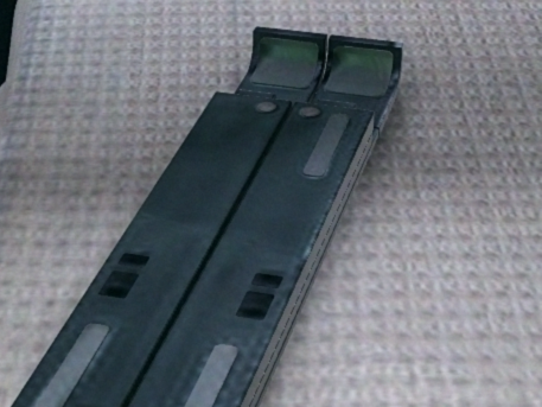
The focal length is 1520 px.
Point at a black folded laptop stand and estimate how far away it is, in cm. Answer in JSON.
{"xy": [148, 374], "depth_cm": 42.1}
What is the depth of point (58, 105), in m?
0.593
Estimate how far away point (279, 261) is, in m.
0.467
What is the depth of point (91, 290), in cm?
45.5
